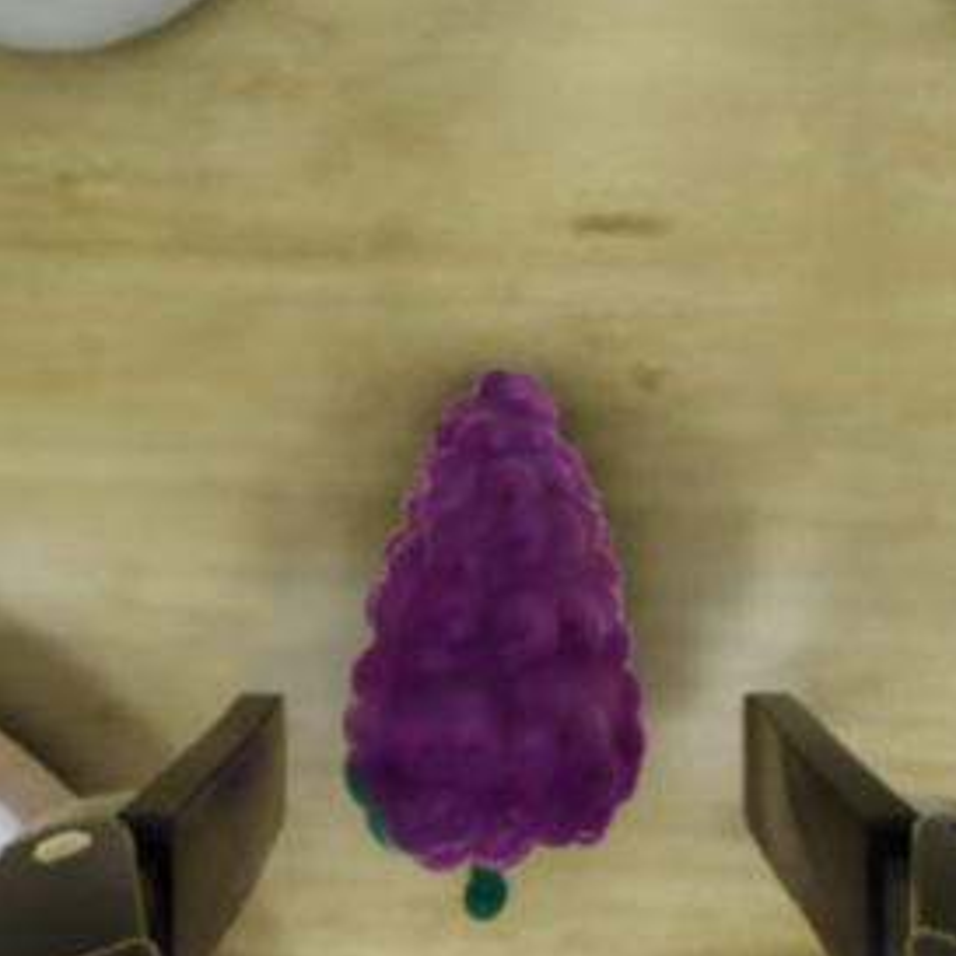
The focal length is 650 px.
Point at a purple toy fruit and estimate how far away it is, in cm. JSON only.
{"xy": [470, 754], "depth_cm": 8.2}
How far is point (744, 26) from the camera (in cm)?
12.6
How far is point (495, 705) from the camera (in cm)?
8.7
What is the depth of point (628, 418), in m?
0.13
